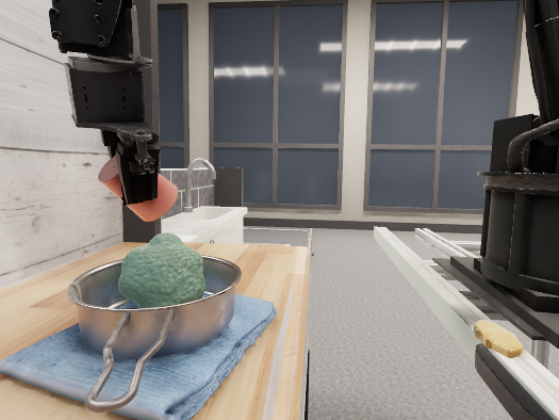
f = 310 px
What's the as-the-crow-flies distance from the silver metal pan near (120, 342) to the cup near (164, 188) (meters)?
Answer: 0.15m
What's the as-the-crow-flies distance from pixel (100, 13) to pixel (289, 401) (meters)?
Answer: 0.24m
What's the as-the-crow-flies distance from pixel (46, 305) to pixel (109, 91) (meters)?
Answer: 0.16m
What's the as-the-crow-flies distance from pixel (540, 350) to pixel (235, 315) (meters)?
Answer: 0.59m
Would you say the cup near (164, 188) is behind pixel (100, 13), depth-wise, from the camera's view?
Answer: yes
